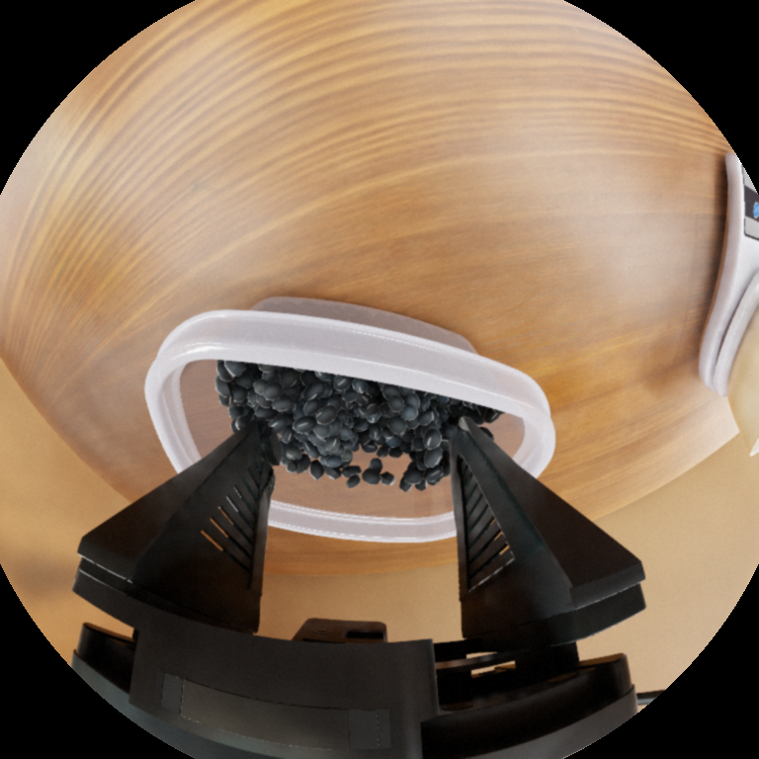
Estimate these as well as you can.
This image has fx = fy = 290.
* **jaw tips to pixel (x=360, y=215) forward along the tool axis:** 6.1 cm
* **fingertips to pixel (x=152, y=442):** 24.8 cm
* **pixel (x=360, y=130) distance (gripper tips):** 12.4 cm
